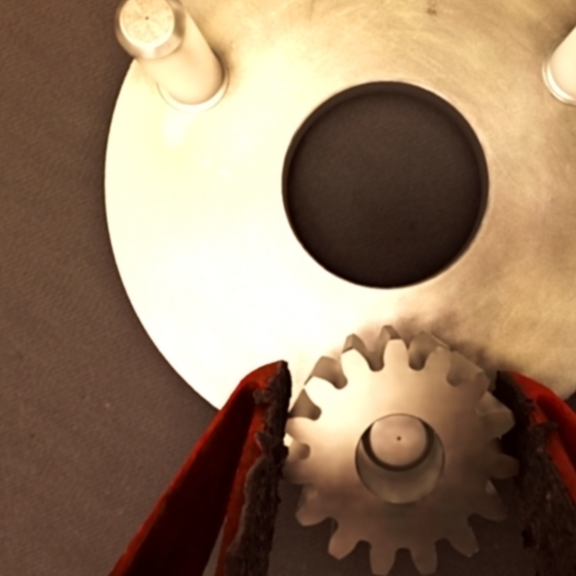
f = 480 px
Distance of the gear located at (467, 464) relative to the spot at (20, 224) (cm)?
12.4 centimetres
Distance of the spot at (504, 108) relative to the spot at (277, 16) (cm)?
5.9 centimetres
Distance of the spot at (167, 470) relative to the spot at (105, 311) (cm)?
4.5 centimetres
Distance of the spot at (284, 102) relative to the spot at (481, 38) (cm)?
5.0 centimetres
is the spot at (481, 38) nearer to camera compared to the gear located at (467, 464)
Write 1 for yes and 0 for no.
0
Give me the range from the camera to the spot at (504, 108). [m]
0.109 metres or so.
